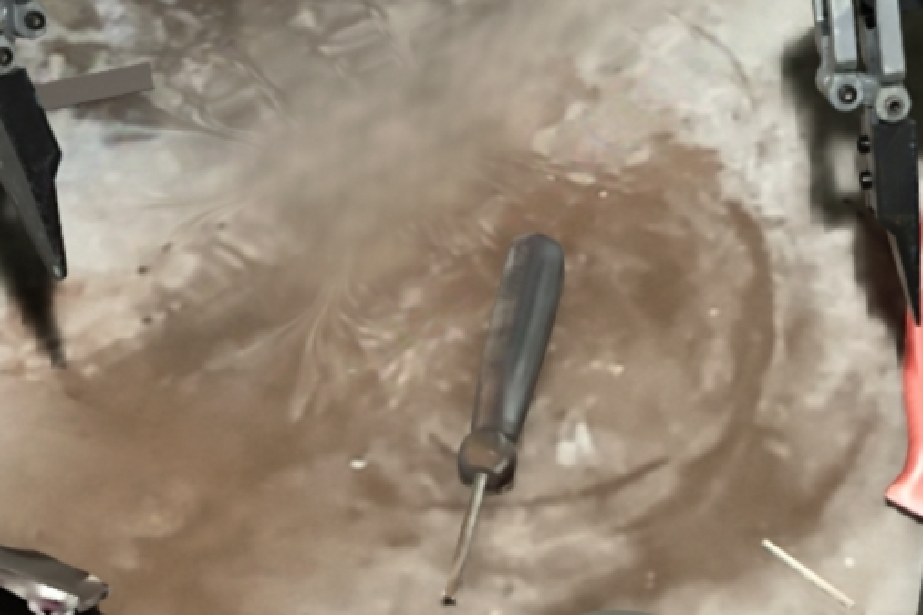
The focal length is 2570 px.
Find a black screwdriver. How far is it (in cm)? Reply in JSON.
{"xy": [506, 402], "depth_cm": 79.0}
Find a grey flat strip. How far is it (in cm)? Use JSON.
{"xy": [110, 88], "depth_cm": 88.7}
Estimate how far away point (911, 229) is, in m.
0.711
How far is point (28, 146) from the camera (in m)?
0.695
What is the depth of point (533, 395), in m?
0.802
